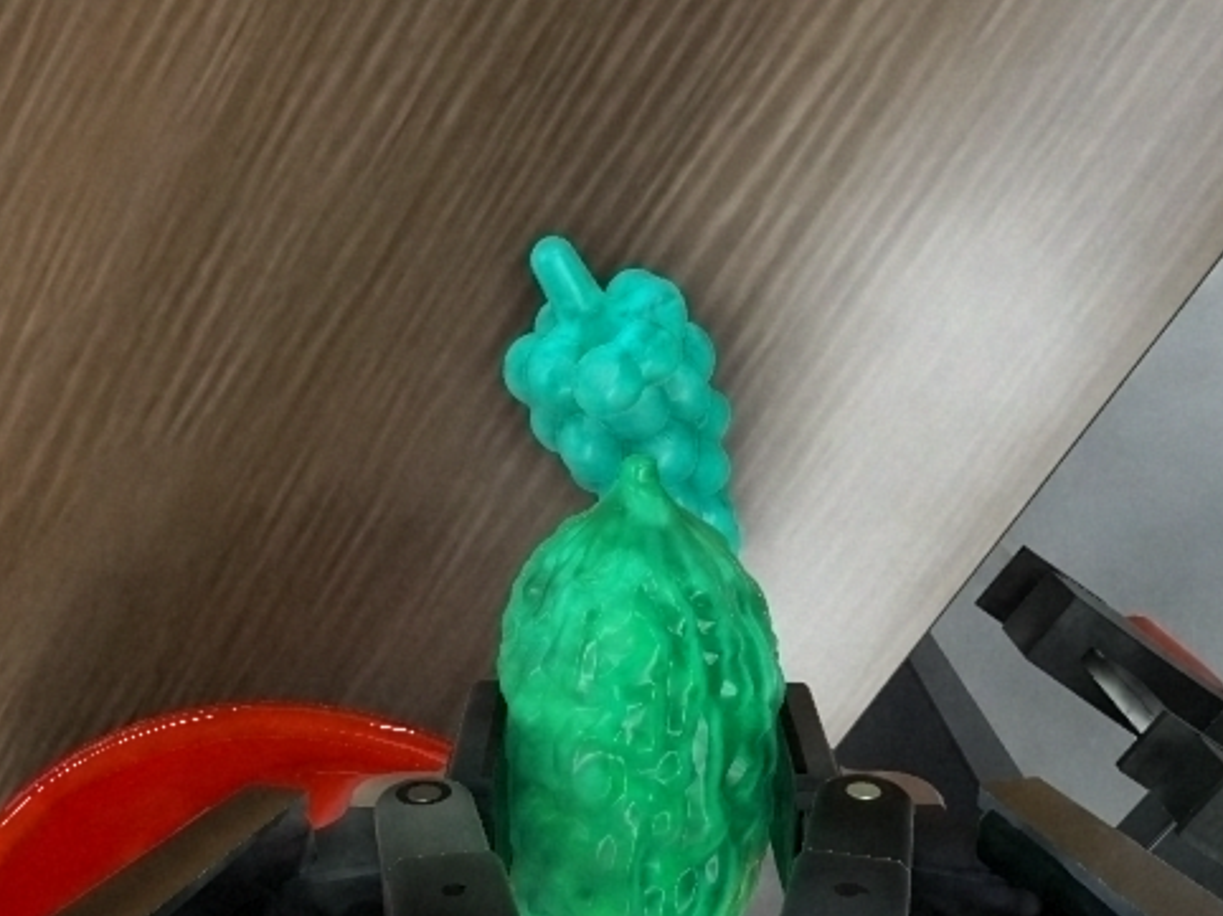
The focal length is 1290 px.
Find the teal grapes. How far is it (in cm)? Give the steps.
Location: (592, 394)
Endpoints: (597, 492), (681, 294)
Size in pixels = √((681 - 597)² + (492 - 294)²) = 215 px
Physical size ≈ 4.3 cm
Distance = focal length · physical size / size in pixels = 1290 · 4.3 / 215 = 25.8 cm
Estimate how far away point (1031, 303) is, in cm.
27.8
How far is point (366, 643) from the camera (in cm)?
30.5
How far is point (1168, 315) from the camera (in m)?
0.278
